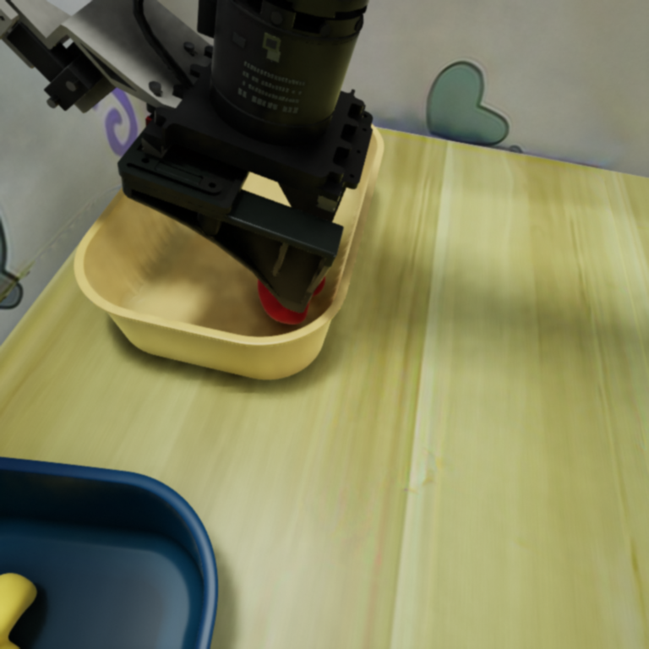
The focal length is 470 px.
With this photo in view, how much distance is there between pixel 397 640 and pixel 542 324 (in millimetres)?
229

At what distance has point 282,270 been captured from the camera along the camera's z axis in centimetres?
25.4

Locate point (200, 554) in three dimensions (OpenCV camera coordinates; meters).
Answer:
(-0.049, 0.090, 0.183)

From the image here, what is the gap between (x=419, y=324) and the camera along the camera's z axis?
33.3cm

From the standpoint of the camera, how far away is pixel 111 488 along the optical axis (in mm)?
202

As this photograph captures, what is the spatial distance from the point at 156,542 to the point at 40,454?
0.287 feet

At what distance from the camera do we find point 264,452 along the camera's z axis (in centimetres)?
27.0

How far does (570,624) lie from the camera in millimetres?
230

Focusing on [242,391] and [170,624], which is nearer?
[170,624]

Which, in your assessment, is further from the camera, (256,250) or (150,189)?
(256,250)

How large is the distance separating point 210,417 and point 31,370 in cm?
11.8

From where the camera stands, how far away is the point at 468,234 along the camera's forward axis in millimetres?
392

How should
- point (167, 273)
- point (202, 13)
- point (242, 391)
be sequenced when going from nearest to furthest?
point (202, 13) < point (242, 391) < point (167, 273)

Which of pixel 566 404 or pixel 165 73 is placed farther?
pixel 566 404

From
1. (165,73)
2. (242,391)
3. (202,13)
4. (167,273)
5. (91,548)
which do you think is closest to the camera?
(202,13)

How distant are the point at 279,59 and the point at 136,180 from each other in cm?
7.7

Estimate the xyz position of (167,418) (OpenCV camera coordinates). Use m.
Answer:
(-0.094, 0.056, 0.278)

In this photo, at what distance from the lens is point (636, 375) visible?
12.59 inches

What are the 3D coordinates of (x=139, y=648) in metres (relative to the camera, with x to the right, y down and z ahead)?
(-0.084, 0.147, 0.211)

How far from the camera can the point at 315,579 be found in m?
0.234

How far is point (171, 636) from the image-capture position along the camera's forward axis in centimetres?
21.4

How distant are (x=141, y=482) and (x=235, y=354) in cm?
8.9

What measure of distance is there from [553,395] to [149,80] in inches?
11.50
